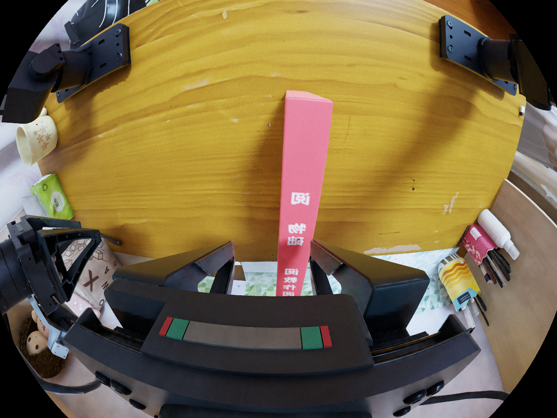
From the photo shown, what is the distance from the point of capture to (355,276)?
0.06 m

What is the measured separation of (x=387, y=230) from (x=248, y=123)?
30.0cm

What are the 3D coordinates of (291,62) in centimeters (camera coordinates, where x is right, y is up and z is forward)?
(1.6, 17.5, 20.1)

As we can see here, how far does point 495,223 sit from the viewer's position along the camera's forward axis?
0.849 ft

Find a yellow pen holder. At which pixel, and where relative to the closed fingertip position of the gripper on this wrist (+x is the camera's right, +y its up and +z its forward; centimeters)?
(463, 290), offset (42.0, -15.7, 17.5)

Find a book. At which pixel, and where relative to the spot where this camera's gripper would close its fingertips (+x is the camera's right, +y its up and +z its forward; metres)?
(296, 194), offset (0.014, 0.035, -0.002)

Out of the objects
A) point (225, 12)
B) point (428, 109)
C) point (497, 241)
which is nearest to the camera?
point (225, 12)

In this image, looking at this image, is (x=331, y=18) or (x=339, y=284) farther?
(x=339, y=284)

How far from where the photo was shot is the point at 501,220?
26.1 cm

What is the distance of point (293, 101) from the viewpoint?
0.09m

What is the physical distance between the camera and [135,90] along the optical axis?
0.698ft

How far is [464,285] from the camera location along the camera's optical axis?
12.03 inches

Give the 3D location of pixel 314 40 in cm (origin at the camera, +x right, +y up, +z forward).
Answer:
(4.3, 20.0, 18.2)

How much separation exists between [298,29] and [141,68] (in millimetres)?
219

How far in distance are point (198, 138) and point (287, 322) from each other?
278mm

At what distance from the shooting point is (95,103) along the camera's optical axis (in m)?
0.21

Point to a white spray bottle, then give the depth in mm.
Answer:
[502,233], 235 mm

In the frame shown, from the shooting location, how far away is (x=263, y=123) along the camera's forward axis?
0.25m

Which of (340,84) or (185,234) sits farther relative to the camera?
(185,234)

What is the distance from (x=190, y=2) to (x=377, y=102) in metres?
0.28
